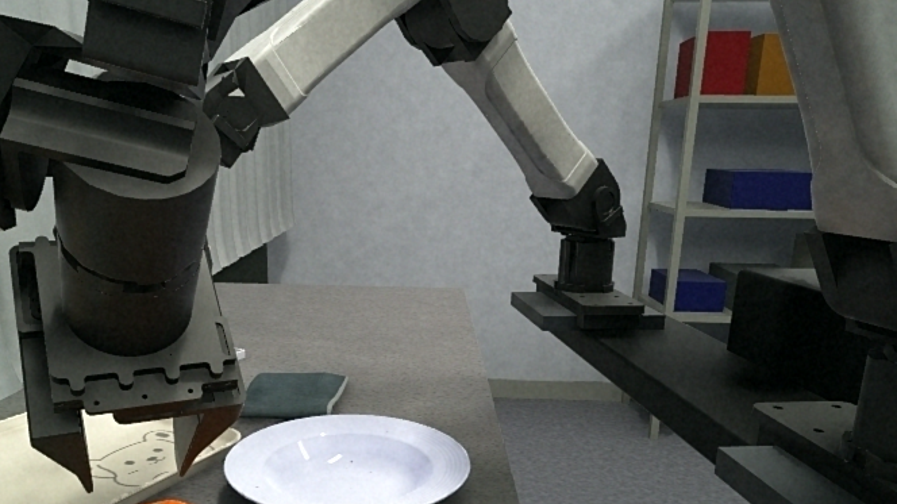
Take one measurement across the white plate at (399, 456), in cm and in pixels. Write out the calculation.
Real span ≈ 21.9 cm
Edge pixels: (224, 469), (469, 469)
Span in the image = 469 − 224 = 245 px
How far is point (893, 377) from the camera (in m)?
0.367
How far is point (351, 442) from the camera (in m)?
0.747
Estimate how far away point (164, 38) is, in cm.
22.6
